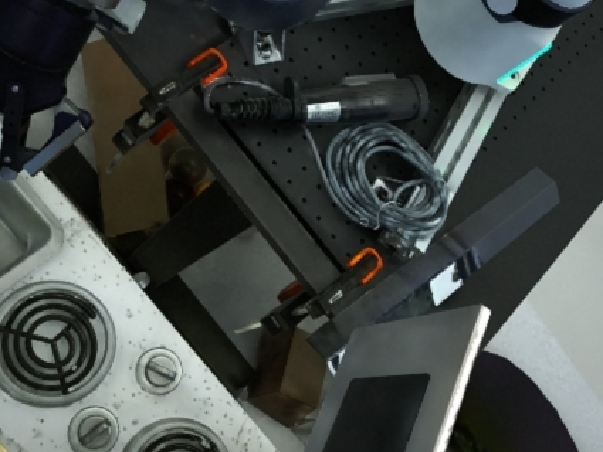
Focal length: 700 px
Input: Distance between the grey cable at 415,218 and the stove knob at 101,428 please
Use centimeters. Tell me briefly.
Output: The distance is about 39.7 centimetres.
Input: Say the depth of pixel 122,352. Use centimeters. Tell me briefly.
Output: Maybe 77.3 centimetres.
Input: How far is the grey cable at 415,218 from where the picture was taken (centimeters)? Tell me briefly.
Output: It's about 74.3 centimetres away.
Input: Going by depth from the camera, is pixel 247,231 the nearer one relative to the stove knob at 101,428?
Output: No.
